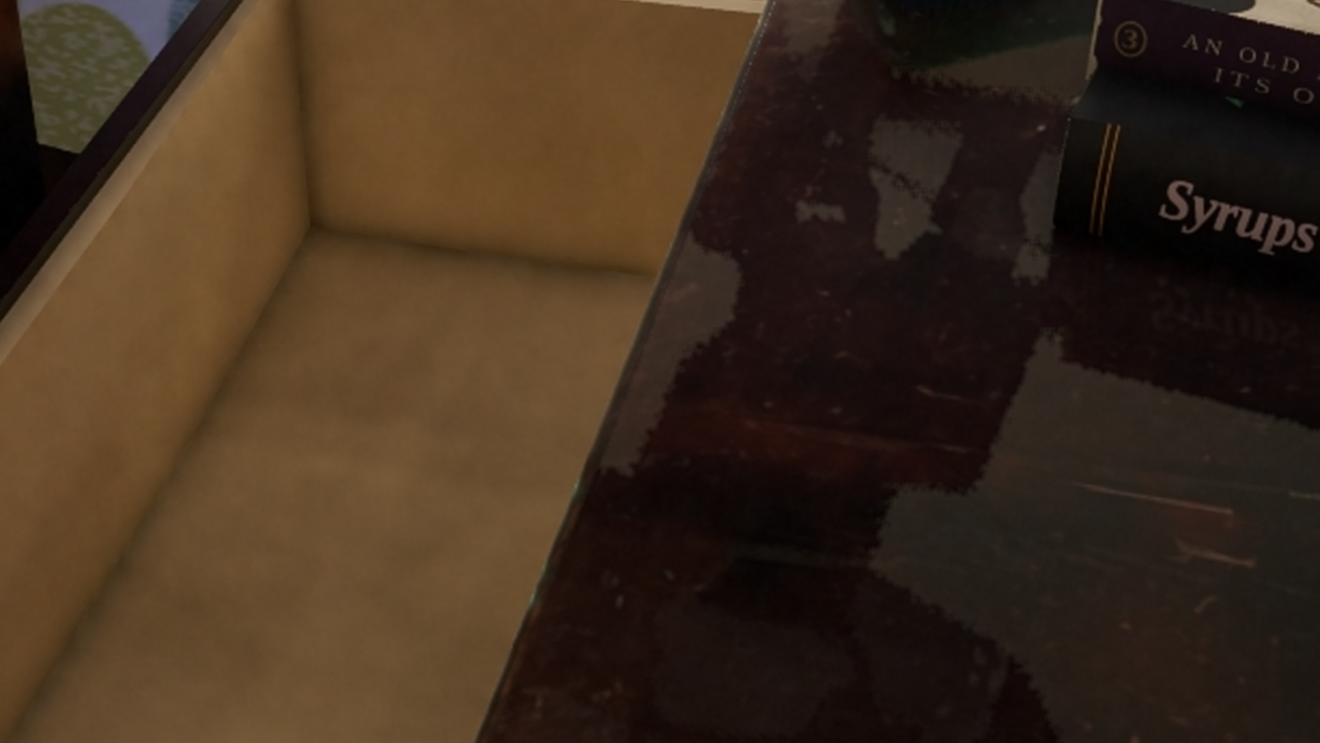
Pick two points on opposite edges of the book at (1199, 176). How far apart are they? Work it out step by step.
True size: about 3.6 cm
Edge pixels: (1182, 254), (1218, 95)
Size in the image = sqrt((1218 - 1182)^2 + (254 - 95)^2) = 163 px
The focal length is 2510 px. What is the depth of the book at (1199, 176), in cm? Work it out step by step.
Depth = focal length * true size / size in the image = 2510 * 3.6 / 163 = 55.4 cm
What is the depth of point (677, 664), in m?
0.45
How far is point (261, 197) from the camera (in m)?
1.03
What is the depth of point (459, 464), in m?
0.95
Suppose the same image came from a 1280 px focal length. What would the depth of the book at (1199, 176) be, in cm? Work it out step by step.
Depth = focal length * true size / size in the image = 1280 * 3.6 / 163 = 28.3 cm
